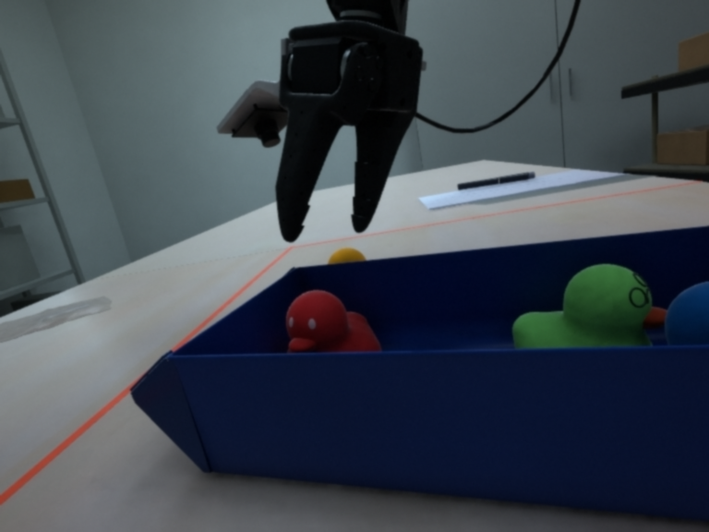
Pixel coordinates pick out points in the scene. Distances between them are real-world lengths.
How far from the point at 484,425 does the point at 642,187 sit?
526 mm

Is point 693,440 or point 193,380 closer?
point 693,440

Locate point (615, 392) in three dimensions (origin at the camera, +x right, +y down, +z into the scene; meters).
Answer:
(0.059, 0.029, 0.094)

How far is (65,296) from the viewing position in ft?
1.692

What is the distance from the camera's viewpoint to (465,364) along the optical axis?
103 millimetres

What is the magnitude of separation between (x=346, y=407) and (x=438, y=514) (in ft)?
0.125

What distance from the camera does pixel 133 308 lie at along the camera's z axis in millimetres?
399

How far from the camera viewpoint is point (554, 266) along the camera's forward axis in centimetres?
18.2

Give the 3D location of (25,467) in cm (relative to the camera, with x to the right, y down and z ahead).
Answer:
(-13.8, 8.5, 17.3)

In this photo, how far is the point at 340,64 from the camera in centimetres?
17.6

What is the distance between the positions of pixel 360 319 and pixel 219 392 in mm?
86

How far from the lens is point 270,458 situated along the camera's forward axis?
0.442 ft

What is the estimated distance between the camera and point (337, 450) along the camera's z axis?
125 mm

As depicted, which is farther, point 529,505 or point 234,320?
point 234,320

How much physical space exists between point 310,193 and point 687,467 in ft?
0.525

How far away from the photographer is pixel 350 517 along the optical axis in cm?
11.9

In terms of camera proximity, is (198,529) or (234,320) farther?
(234,320)
